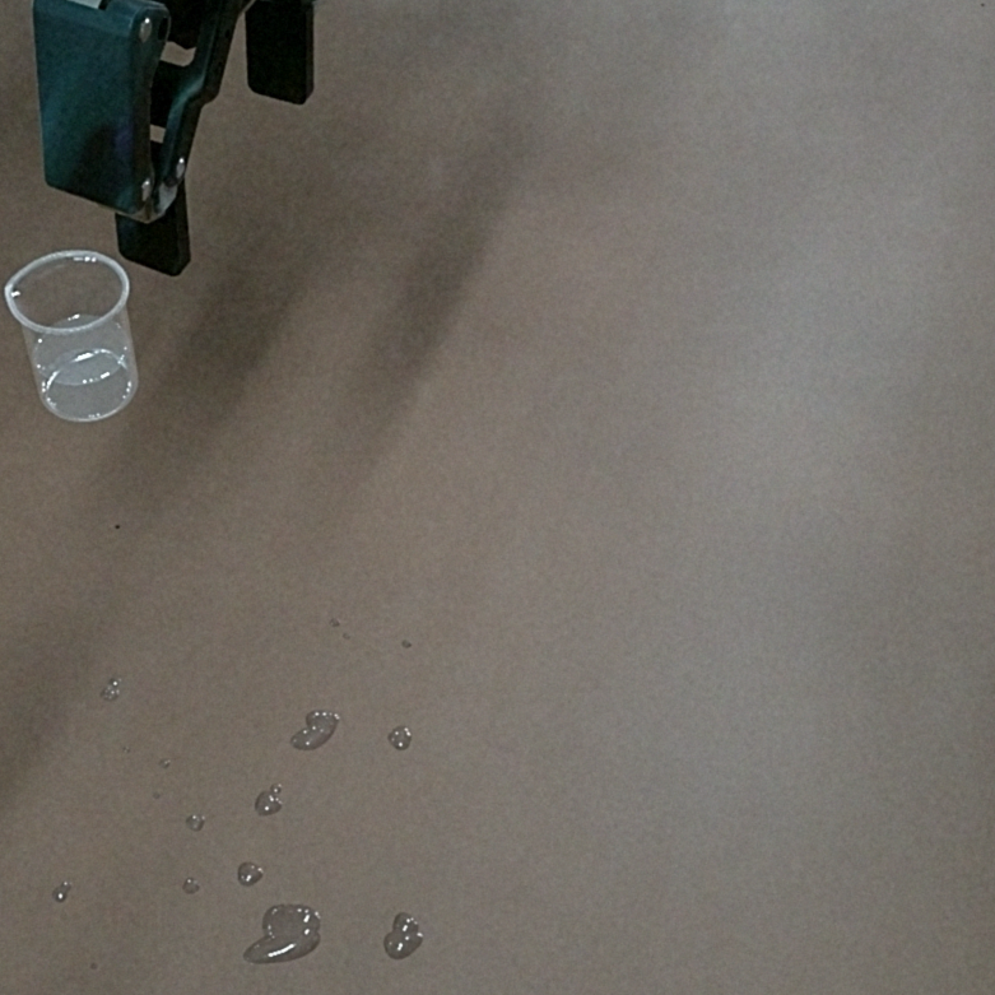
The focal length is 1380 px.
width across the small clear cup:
4 cm.
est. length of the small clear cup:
7 cm.
